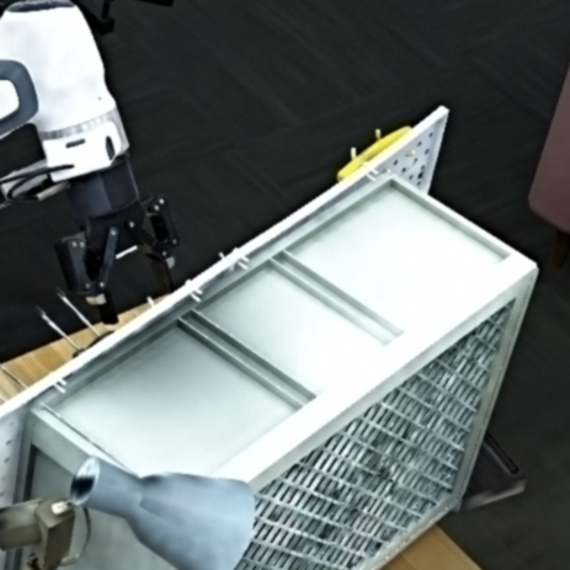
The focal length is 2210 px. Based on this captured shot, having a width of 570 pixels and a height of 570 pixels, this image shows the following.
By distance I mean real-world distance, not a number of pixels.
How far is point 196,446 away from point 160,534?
8.21 inches

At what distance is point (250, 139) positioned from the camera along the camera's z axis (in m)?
4.358

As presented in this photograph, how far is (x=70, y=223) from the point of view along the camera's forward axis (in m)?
4.088

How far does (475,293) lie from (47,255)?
1739mm

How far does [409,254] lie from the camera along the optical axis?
2.444m

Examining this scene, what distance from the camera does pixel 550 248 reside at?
426.7cm

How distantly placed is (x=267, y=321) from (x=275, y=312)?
0.018 metres

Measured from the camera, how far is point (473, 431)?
102.41 inches

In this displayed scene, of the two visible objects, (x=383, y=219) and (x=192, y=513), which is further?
(x=383, y=219)

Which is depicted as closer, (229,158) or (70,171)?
(70,171)

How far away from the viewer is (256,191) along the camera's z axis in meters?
4.245

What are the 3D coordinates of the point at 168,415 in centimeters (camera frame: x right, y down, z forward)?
(-11.6, 13.0, 220.1)

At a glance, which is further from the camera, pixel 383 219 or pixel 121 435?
pixel 383 219

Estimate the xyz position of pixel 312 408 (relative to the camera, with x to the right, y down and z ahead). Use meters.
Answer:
(0.027, 0.124, 2.225)

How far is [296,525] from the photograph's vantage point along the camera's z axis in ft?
7.619

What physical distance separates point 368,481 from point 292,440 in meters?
0.256

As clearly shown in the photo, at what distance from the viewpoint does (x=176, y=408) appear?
221.1cm

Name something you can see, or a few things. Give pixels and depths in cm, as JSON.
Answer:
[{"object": "desk lamp", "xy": [201, 531], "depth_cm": 198.4}]
